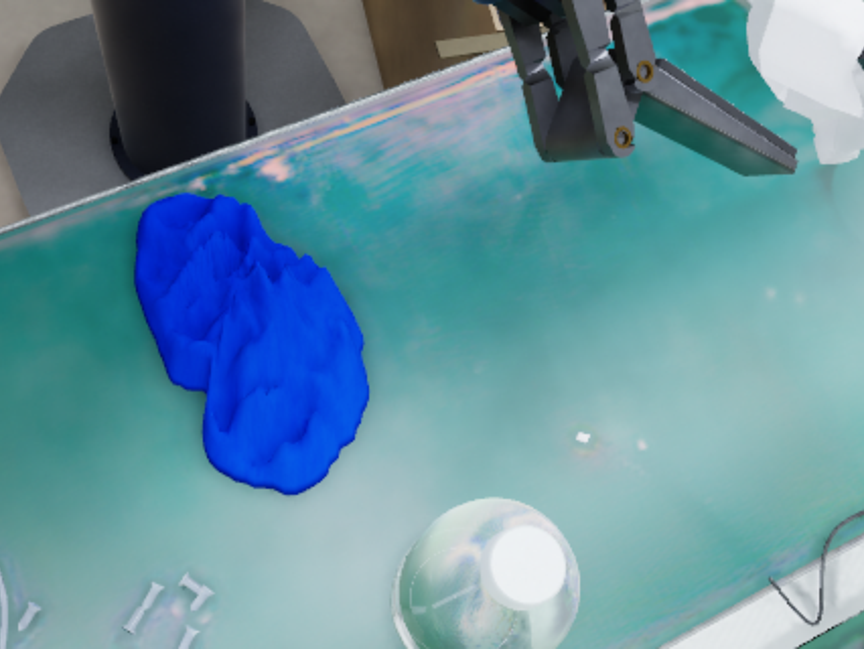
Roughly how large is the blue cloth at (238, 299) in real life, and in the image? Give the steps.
True span ≈ 20.7 cm
Edges: (186, 192), (324, 476)
Apparent span = √((324 - 186)² + (476 - 192)²) = 316 px
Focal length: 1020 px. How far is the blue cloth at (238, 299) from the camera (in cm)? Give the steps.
Distance from the camera = focal length × true span / apparent span = 1020 × 20.7 / 316 = 66.8 cm
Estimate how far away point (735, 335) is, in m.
0.689
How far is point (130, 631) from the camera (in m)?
0.571
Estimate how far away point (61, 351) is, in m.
0.627
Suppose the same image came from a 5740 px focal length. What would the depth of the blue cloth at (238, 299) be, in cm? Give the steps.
Distance from the camera = focal length × true span / apparent span = 5740 × 20.7 / 316 = 376.0 cm
